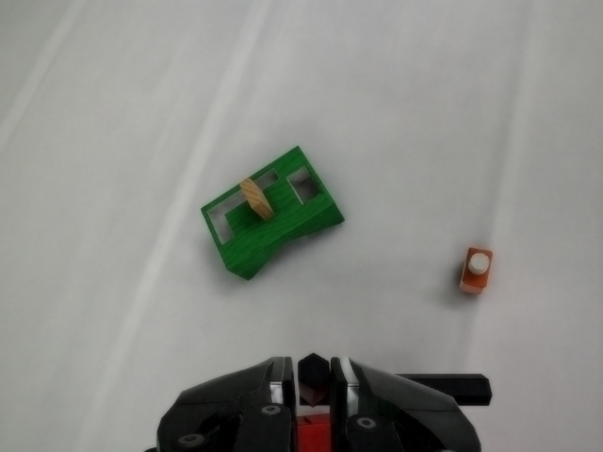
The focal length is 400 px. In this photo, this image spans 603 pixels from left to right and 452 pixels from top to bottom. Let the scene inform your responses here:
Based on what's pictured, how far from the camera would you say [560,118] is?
275 mm

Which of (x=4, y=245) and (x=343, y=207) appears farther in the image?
(x=4, y=245)

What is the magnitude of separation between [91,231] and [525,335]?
0.362 m

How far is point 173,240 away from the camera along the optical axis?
0.339 meters

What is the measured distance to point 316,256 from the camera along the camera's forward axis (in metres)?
0.295

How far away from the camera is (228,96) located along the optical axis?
14.84 inches

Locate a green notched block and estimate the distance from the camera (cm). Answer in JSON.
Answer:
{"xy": [304, 199], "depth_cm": 29.2}

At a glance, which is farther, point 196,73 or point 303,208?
point 196,73

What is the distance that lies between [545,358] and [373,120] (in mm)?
204

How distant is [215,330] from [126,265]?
0.357 feet

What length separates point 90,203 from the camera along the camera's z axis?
0.384 metres

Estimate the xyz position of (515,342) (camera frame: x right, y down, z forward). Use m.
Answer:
(0.129, 0.070, 0.238)

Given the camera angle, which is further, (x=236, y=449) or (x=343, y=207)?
(x=343, y=207)

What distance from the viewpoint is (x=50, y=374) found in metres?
0.331

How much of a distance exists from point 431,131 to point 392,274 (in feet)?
0.377

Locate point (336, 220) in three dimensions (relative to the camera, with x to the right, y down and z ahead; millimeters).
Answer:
(26, -4, 290)

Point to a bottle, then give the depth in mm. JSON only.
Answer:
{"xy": [478, 256], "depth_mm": 226}

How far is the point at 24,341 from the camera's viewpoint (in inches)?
13.83

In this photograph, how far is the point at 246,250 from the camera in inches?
10.80
